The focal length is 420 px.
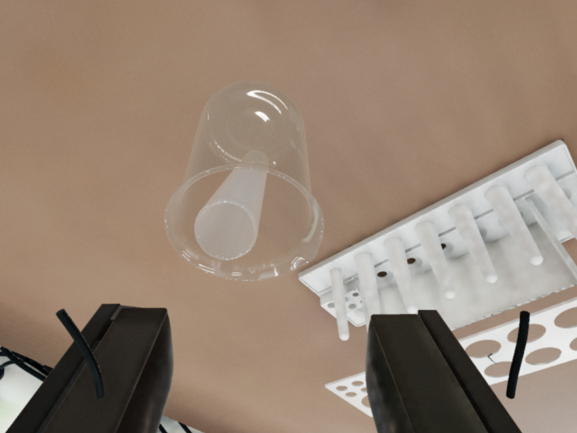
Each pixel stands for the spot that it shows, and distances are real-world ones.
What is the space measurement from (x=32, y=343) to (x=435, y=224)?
1.378 feet

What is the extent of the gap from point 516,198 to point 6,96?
0.36 meters

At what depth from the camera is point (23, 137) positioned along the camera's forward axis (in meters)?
0.28

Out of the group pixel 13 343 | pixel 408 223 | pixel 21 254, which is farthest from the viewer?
pixel 13 343

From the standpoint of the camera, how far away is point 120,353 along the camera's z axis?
8.0cm

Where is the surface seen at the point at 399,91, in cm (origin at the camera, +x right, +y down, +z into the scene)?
(7.0, -7.9, 26.6)

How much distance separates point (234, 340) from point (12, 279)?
0.22 meters

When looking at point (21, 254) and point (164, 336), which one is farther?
point (21, 254)

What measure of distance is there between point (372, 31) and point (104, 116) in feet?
0.58

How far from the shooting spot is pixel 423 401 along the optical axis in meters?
0.07

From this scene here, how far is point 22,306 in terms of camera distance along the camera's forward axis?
0.41 m

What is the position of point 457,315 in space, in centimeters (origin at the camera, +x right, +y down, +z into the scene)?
(13.1, 7.7, 33.3)

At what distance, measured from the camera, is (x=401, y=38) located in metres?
0.24

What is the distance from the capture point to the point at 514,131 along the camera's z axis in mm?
288

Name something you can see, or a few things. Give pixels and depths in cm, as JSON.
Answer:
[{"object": "translucent test tube", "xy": [231, 221], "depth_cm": 15.9}, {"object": "white test tube rack", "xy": [494, 264], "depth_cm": 33.9}]

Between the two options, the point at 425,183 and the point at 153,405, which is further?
the point at 425,183

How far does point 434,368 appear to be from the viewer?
3.12 inches

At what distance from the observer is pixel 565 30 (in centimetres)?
24.4
